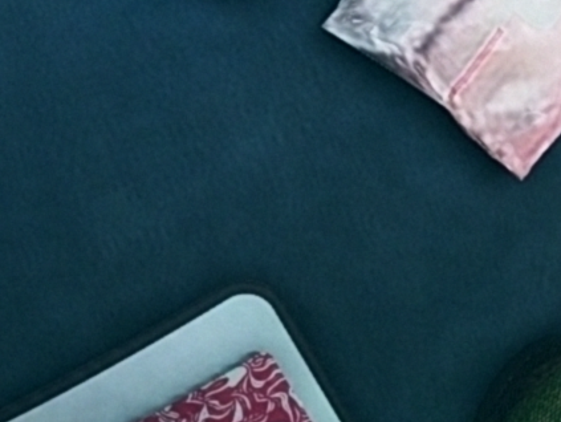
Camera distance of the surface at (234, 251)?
20.1 cm
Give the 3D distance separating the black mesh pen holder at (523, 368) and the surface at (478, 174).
7.8 cm
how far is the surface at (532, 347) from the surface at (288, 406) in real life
9.9 cm
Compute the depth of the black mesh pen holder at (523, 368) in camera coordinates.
22.2 cm
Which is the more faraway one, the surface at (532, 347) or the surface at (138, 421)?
The surface at (532, 347)
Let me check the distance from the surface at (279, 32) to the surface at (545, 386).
15.6 cm
